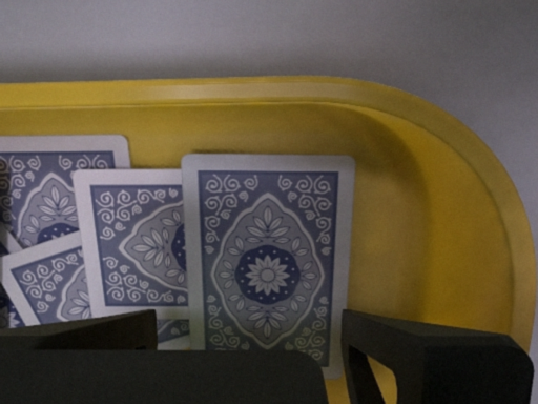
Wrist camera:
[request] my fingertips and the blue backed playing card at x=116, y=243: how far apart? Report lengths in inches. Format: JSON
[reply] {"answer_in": 2.2}
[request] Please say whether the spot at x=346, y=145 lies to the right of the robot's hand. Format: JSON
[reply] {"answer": true}
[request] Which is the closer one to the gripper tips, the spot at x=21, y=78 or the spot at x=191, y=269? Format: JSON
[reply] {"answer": "spot at x=191, y=269"}
